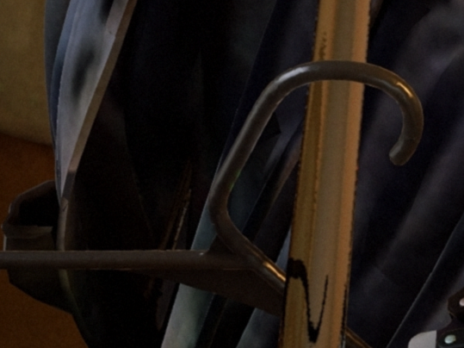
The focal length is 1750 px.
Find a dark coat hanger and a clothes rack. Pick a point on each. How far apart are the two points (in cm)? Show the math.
Dark coat hanger: at (244, 261), depth ≈ 64.2 cm
Clothes rack: at (326, 195), depth ≈ 62.8 cm
Offset in the image plane ≈ 3.9 cm
Depth offset = 64.2 - 62.8 = 1.4 cm
Total distance = √(offset in the image plane² + depth offset²) = √(3.9² + 1.4²) = 4.1 cm
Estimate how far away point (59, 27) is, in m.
1.329
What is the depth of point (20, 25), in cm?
226.5
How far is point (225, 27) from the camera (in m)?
1.242
